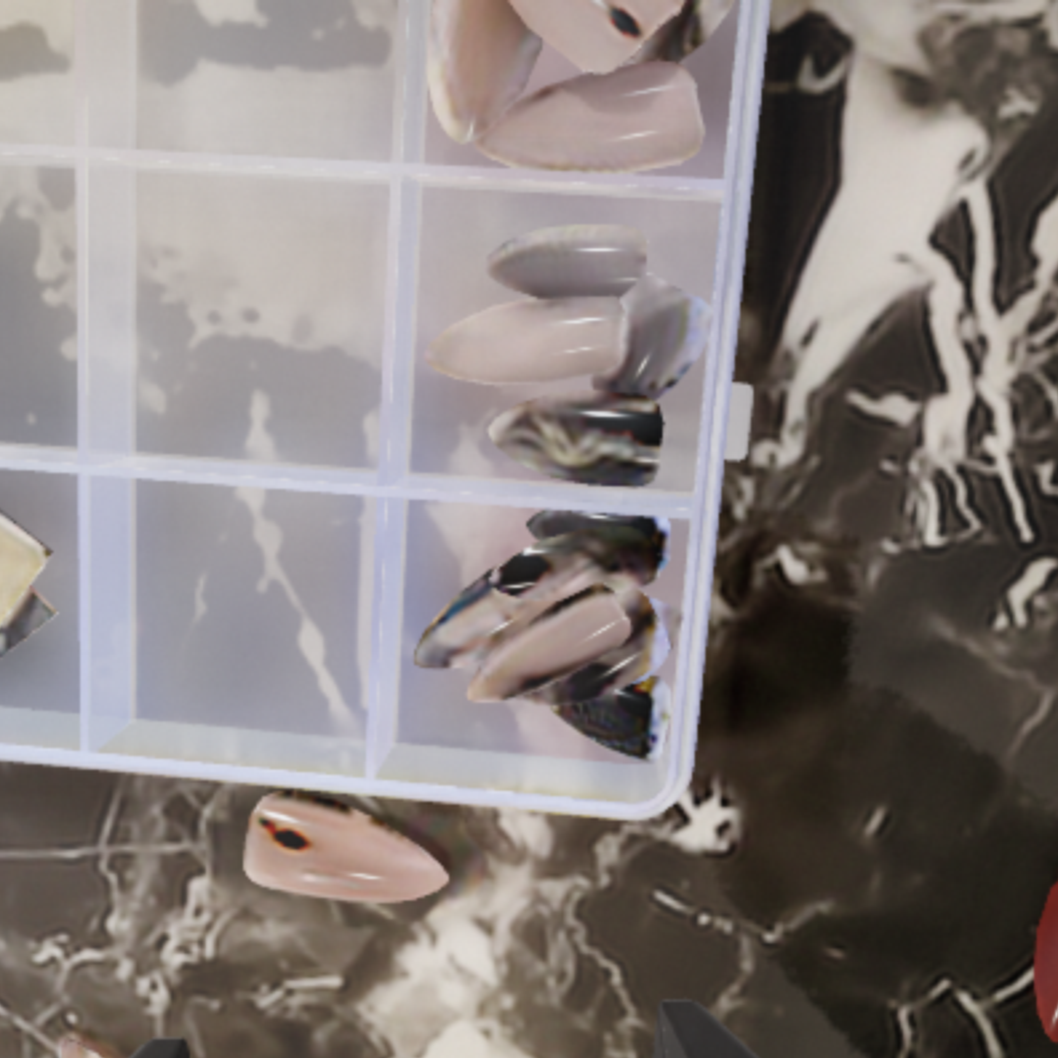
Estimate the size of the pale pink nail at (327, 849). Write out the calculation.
Real size ≈ 2.5 cm
Edge pixels: (248, 833), (446, 873)
Size in the image = √((446 − 248)² + (873 − 833)²) = 202 px
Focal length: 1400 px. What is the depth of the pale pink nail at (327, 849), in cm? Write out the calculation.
Depth = focal length × real size ÷ size in the image = 1400 × 2.5 ÷ 202 = 17.3 cm
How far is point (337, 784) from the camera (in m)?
0.155
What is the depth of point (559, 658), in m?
0.159
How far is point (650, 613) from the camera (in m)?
0.157
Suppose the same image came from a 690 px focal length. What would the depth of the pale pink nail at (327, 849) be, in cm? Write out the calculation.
Depth = focal length × real size ÷ size in the image = 690 × 2.5 ÷ 202 = 8.5 cm
